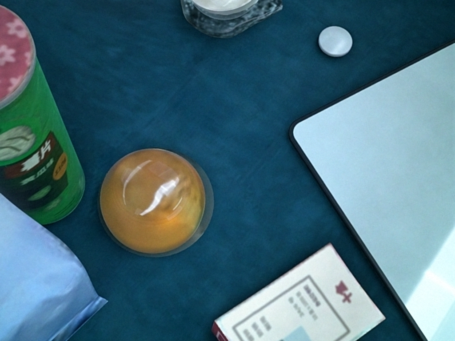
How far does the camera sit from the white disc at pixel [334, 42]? 640 mm
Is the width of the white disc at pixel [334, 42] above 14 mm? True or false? True
